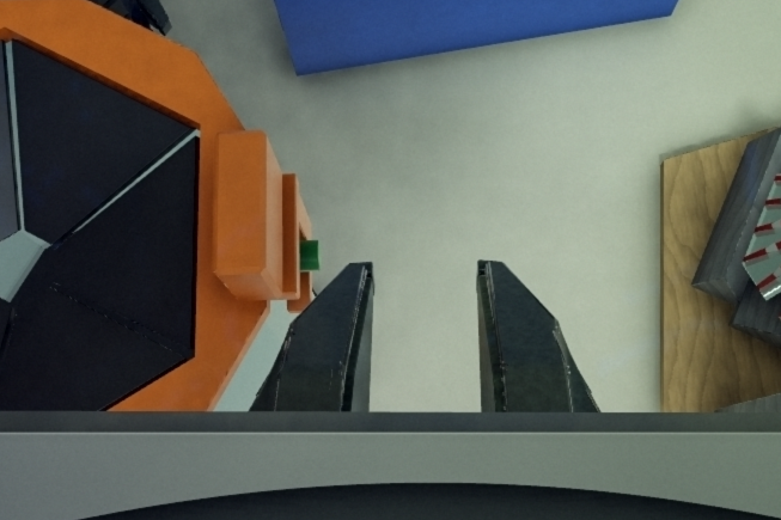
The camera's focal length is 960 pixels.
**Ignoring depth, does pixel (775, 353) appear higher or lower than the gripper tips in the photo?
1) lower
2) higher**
1

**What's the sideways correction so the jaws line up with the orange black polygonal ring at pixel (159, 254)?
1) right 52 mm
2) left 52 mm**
2

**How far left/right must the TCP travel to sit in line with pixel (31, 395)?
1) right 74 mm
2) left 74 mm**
2

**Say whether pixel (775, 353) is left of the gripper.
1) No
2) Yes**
1

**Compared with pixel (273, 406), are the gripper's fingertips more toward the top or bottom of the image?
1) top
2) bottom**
1

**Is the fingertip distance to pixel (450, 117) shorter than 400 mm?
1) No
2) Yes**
2

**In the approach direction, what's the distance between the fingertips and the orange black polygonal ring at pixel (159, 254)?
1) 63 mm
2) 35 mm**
2

